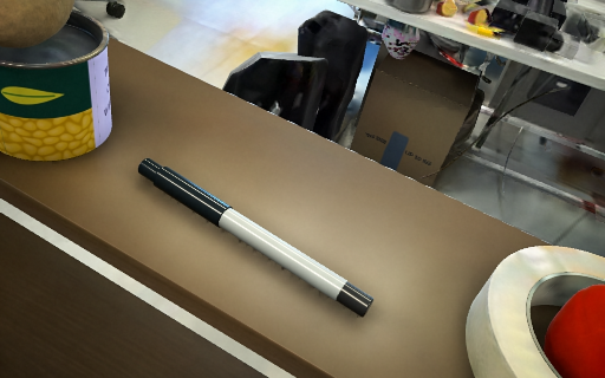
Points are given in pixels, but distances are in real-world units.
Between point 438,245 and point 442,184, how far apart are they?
1.500 metres

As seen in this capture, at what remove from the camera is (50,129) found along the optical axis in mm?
248

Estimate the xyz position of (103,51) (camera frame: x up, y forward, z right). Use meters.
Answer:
(0.069, 0.251, -0.099)

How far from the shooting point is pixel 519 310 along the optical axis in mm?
214

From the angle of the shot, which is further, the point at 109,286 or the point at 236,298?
the point at 109,286

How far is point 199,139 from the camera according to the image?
0.299 meters

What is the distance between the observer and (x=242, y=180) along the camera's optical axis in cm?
28.0

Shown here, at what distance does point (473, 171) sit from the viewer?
1810mm

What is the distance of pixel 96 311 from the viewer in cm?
34.4

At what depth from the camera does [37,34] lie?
0.225 m

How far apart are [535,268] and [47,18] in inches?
9.88

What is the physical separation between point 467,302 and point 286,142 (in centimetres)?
14.2

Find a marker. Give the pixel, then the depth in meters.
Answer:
(239, 222), 0.239 meters

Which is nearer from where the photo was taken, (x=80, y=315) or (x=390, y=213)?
(x=390, y=213)

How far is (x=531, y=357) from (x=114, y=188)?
0.206 meters

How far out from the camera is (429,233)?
0.277 m

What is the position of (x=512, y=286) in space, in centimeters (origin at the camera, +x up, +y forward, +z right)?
(-4.4, 22.4, 9.4)

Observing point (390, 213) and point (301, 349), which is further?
point (390, 213)
